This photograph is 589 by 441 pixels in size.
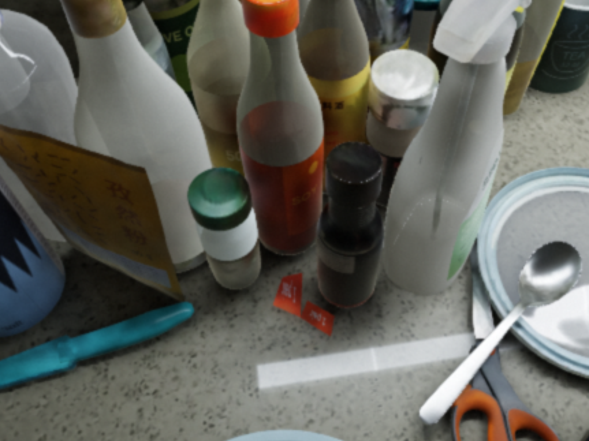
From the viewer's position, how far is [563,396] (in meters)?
0.453

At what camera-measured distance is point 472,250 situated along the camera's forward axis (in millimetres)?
512

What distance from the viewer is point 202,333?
1.617 feet

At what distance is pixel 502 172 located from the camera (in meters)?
0.559

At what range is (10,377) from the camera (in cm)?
47.3

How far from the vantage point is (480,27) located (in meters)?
0.290

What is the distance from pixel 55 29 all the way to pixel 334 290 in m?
0.356

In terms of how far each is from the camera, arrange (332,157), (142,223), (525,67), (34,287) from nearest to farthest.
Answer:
(332,157) < (142,223) < (34,287) < (525,67)

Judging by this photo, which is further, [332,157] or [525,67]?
[525,67]

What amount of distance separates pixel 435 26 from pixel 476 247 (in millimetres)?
182

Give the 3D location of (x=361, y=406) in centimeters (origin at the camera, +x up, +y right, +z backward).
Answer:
(-13.2, 4.8, -45.8)

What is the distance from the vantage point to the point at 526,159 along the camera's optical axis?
0.565 meters

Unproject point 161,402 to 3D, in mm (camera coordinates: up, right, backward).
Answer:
(-128, -93, -467)

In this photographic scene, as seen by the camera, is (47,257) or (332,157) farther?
(47,257)

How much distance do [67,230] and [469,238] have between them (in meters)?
0.300

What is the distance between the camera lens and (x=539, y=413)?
0.448 meters

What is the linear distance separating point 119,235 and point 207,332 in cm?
10.2
